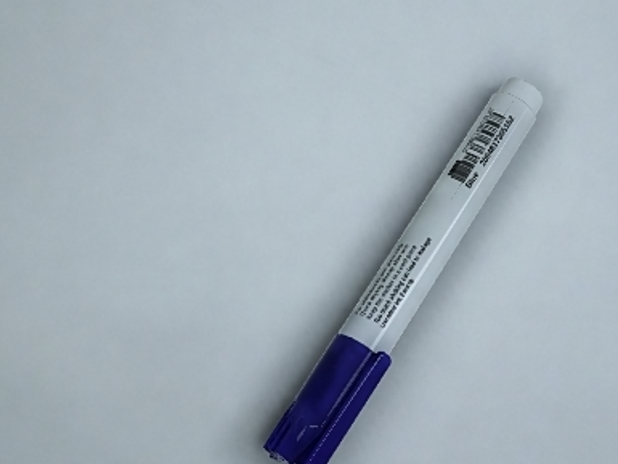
Depth reading at the white marker located at (395, 281)? (in centimetres) Return JSON.
Answer: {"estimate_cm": 40.5}
What depth would a depth sensor at the camera report for the spot at pixel (483, 289)? (in centimetres) Return JSON.
Answer: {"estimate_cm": 42.7}
What's the camera depth reading for the spot at pixel (459, 350)? (in centimetres) Return JSON.
Answer: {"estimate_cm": 42.2}
If I'm looking through this camera, how far away is the spot at pixel (29, 53)? (in centimetres) Return JSON.
Answer: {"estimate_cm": 41.2}
What's the range from the camera to the spot at pixel (405, 71)? (in centimetres) Return JSON.
Answer: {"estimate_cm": 43.5}
I need to know if the spot at pixel (211, 450) is closer than 20 centimetres to the camera. Return JSON.
Answer: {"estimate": false}
How far does the spot at pixel (162, 394) lie from the point of view of this shot? (in centimetres) Return JSON.
Answer: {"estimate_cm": 40.2}
